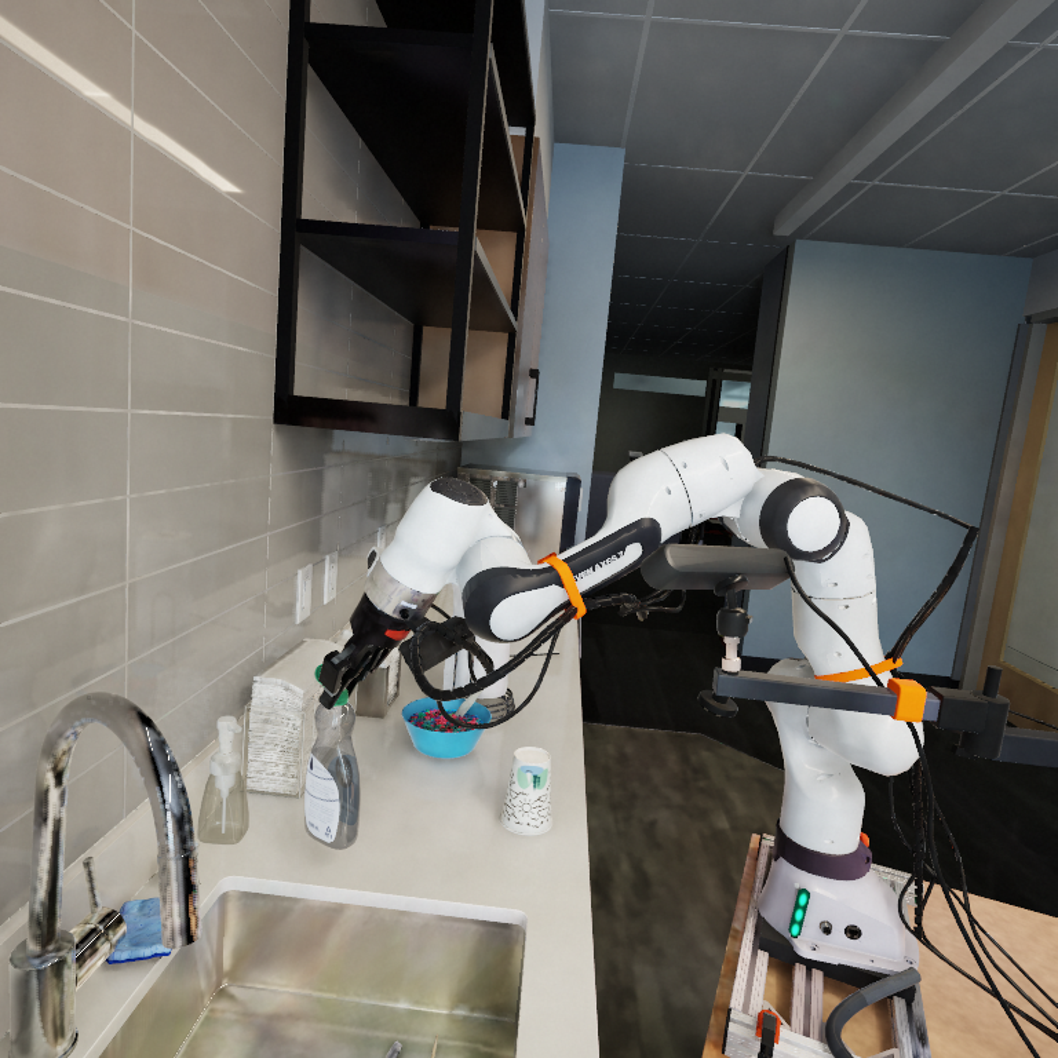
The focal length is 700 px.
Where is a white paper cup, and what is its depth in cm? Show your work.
Location: (531, 792)
Endpoints: (506, 791), (550, 791)
Apparent size = 550 - 506 = 44 px
Real size ≈ 7.0 cm
Depth = focal length · real size / apparent size = 700 · 7.0 / 44 = 111.4 cm
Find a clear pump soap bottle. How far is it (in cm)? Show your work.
Location: (216, 827)
Endpoints: (223, 775), (223, 844)
Apparent size = 844 - 775 = 69 px
Real size ≈ 10.1 cm
Depth = focal length · real size / apparent size = 700 · 10.1 / 69 = 102.5 cm
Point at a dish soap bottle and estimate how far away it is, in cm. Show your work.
Location: (334, 733)
Endpoints: (332, 708), (332, 848)
Apparent size = 848 - 708 = 140 px
Real size ≈ 19.6 cm
Depth = focal length · real size / apparent size = 700 · 19.6 / 140 = 98.0 cm
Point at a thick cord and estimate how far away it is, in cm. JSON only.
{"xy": [831, 1028], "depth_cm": 87.4}
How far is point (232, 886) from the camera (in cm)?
95.2
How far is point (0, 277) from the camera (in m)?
0.617
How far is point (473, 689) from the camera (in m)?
0.739
